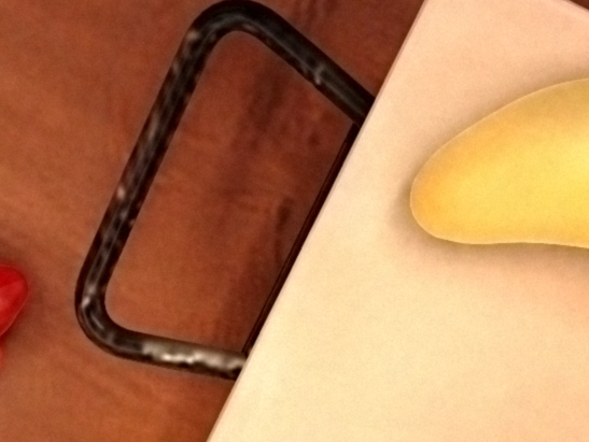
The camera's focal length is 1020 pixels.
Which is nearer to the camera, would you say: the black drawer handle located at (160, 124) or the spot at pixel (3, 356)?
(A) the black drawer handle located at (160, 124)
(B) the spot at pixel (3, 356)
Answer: A
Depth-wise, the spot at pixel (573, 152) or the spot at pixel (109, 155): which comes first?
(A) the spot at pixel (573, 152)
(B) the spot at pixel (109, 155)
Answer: A
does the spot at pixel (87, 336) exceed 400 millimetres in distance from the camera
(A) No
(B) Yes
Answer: A
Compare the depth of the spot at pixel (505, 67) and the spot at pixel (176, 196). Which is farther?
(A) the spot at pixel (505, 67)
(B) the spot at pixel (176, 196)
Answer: B
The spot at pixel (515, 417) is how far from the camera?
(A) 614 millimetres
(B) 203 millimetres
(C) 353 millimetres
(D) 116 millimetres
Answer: B
